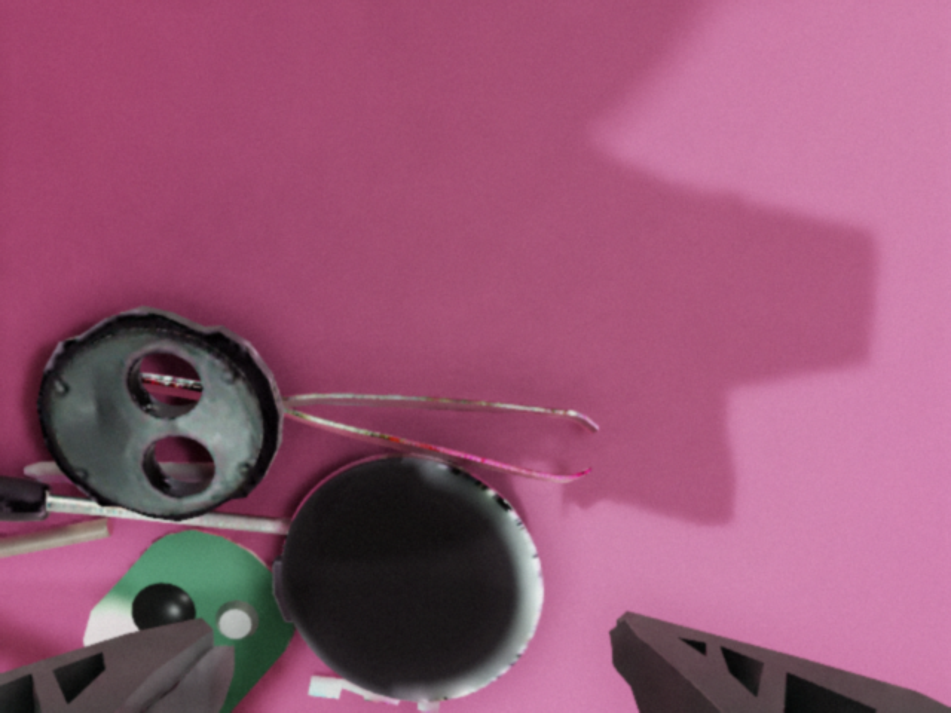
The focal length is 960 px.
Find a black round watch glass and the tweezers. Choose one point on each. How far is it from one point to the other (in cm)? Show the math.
Black round watch glass: pixel (448, 569), depth ≈ 14.0 cm
Tweezers: pixel (409, 403), depth ≈ 13.9 cm
Gap in the image plane ≈ 2.5 cm
Depth gap = 14.0 - 13.9 = 0.1 cm
Total distance = √(gap in the image plane² + depth gap²) = √(2.5² + 0.1²) = 2.5 cm
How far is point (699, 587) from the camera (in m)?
0.150
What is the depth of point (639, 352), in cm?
14.2
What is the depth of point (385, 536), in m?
0.140
